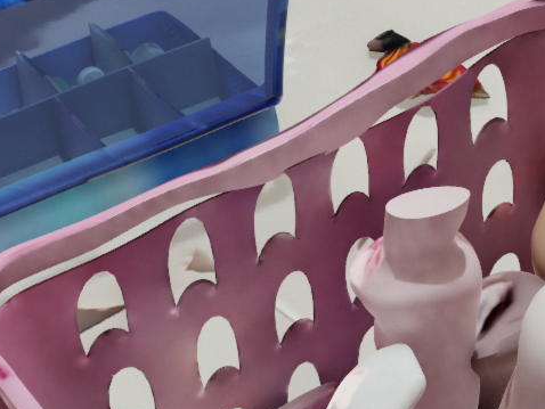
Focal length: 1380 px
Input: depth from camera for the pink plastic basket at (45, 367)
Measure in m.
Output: 0.405m
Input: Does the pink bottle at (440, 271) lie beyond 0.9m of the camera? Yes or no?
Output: no
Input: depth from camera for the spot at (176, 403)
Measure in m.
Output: 0.439m
